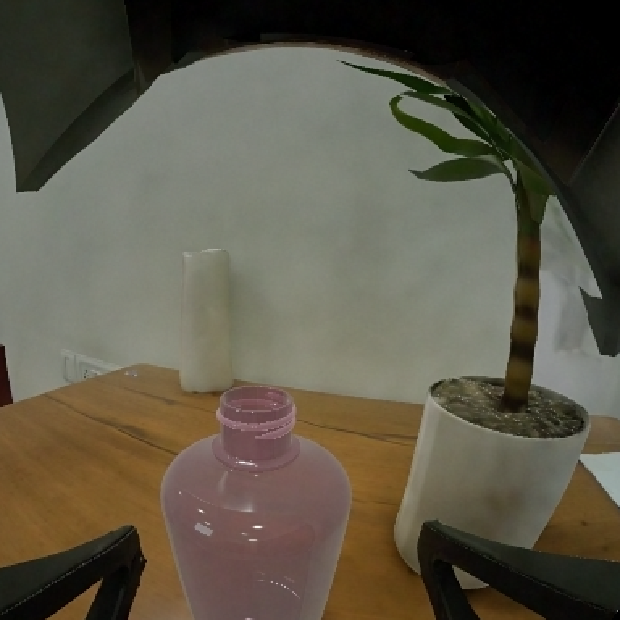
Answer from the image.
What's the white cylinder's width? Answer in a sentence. The estimated width of the white cylinder is 7.5 cm.
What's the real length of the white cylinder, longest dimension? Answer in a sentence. The longest visible dimension of the white cylinder is 20.4 cm.
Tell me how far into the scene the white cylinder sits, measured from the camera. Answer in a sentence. Along the camera's viewing axis, the white cylinder is 43.8 cm out.
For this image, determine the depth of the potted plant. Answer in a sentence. The potted plant has a depth from the camera of 10.6 cm.
